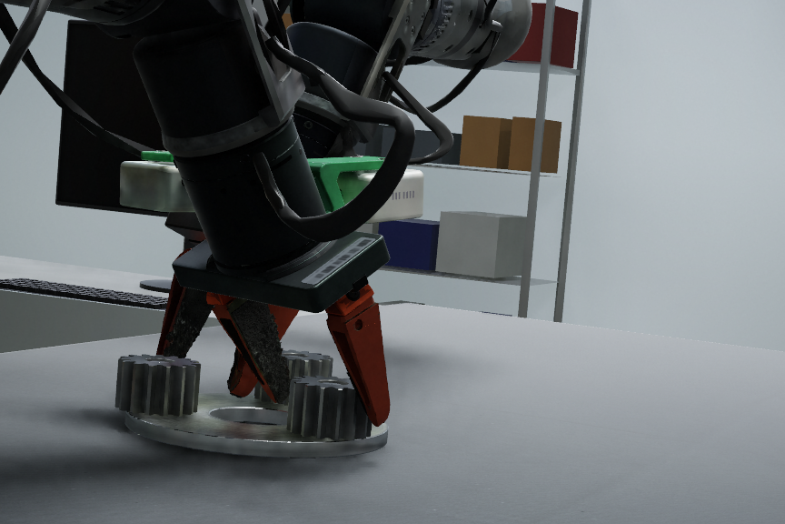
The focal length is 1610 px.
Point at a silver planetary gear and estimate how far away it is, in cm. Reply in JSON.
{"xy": [140, 381], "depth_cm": 81.3}
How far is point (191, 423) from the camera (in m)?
0.81
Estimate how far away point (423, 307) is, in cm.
158.3
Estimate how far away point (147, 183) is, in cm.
82.7
